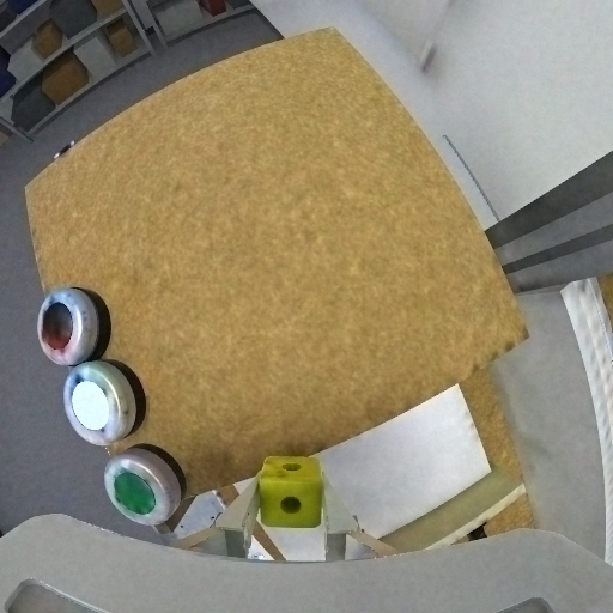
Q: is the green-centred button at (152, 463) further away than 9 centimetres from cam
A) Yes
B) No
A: A
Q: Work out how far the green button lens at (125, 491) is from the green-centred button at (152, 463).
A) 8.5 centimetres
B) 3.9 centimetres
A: B
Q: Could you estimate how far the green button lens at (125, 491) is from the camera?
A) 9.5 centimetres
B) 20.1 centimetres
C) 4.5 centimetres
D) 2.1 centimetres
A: B
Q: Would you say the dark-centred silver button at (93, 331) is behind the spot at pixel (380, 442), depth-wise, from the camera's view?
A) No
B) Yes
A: A
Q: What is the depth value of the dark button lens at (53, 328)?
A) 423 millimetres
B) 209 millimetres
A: B
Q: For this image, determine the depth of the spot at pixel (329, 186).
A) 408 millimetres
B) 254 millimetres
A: B
